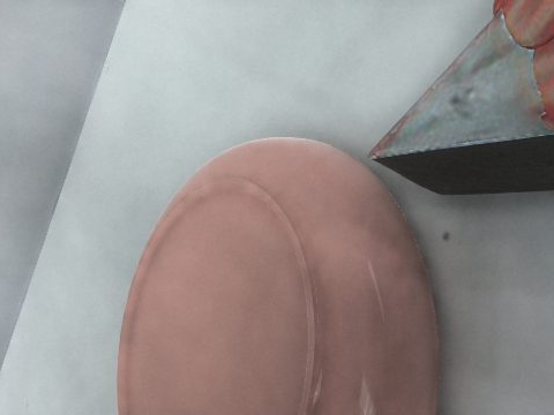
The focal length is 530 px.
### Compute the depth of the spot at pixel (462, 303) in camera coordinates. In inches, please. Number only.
6.7

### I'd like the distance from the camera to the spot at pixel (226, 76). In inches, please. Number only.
12.4

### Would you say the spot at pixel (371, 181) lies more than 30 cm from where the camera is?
No.

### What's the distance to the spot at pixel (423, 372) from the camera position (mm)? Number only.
165

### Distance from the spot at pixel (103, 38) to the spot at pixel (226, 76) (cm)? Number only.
23.8

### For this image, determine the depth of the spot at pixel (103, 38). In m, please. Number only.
0.492

